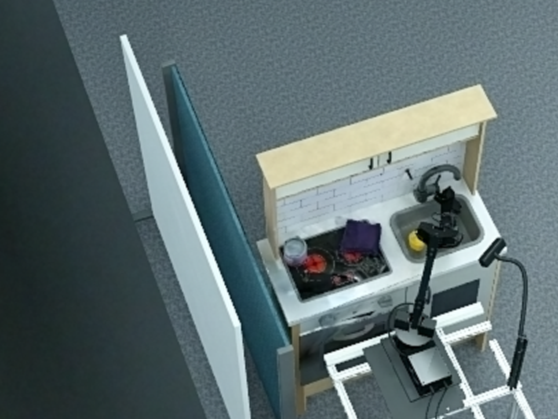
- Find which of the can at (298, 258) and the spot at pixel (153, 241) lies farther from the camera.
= spot at pixel (153, 241)
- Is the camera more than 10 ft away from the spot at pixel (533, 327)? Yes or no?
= Yes
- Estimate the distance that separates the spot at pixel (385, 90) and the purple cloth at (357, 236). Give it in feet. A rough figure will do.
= 4
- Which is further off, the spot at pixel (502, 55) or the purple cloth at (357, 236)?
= spot at pixel (502, 55)
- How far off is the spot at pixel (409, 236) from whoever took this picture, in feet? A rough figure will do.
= 14
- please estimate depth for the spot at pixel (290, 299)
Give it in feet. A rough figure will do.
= 14
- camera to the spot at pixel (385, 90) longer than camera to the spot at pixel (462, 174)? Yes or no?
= Yes
